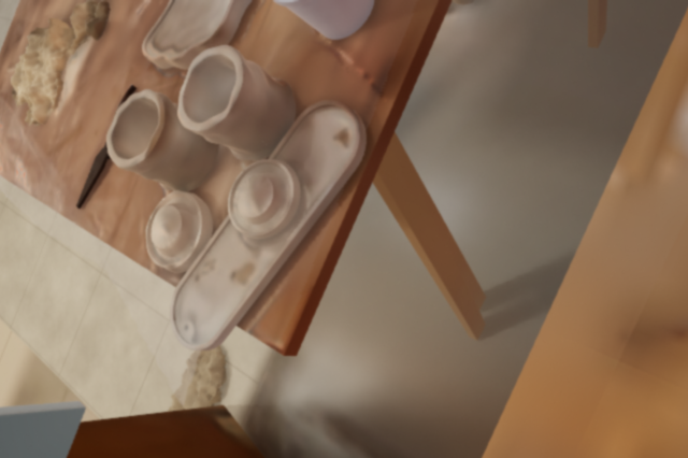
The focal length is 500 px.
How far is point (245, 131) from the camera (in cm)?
43.7
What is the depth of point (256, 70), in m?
0.433
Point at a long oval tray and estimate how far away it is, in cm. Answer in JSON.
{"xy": [210, 278], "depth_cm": 47.2}
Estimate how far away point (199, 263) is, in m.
0.482
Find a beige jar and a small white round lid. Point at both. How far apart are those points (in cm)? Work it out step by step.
Beige jar: pixel (173, 157), depth ~ 47.2 cm
Small white round lid: pixel (171, 231), depth ~ 48.9 cm
Gap across the image ~ 7.0 cm
Depth gap = 48.9 - 47.2 = 1.7 cm
Straight-line distance = sqrt(gap across the image**2 + depth gap**2) = sqrt(7.0**2 + 1.7**2) = 7.2 cm
